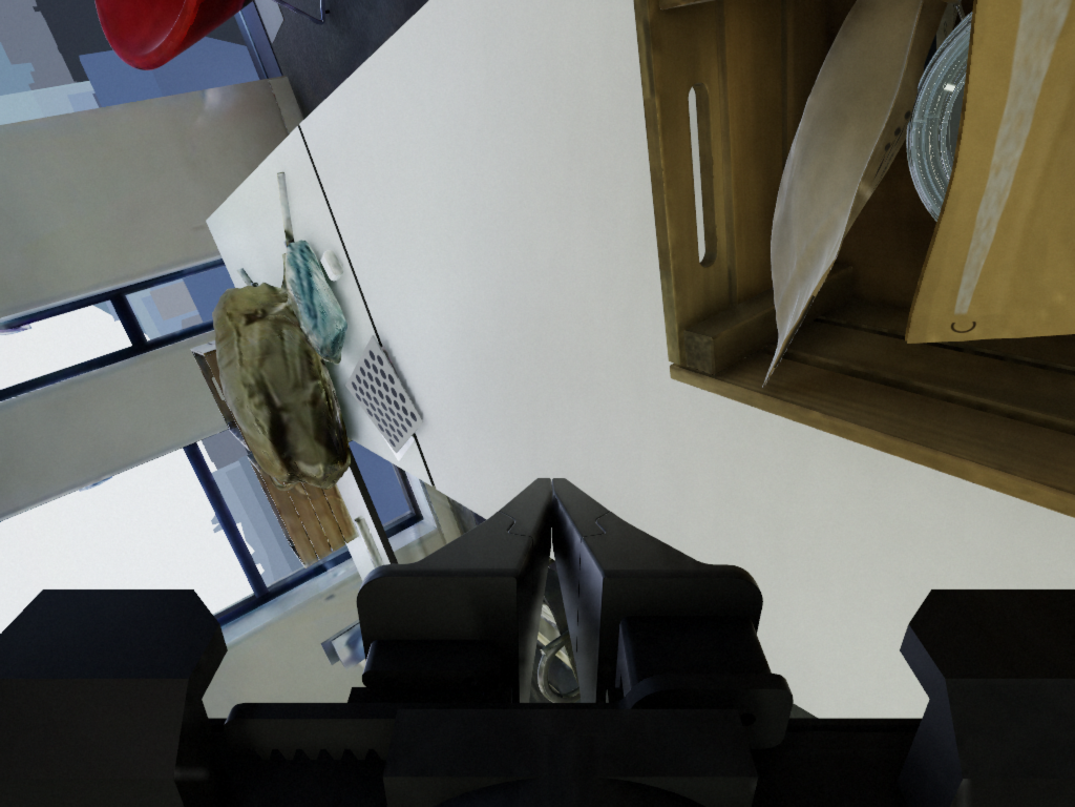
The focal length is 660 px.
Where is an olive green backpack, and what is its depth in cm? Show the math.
Pixel: (302, 421)
Opposite edges: (224, 400), (325, 364)
Apparent size = sqrt((325 - 224)^2 + (400 - 364)^2) = 107 px
True size ≈ 26.0 cm
Distance from the camera = focal length * true size / apparent size = 660 * 26.0 / 107 = 160.4 cm
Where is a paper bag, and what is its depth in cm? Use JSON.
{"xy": [856, 137], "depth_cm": 25.3}
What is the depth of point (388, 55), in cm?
79.3
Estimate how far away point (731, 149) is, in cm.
34.6
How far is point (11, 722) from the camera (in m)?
0.093
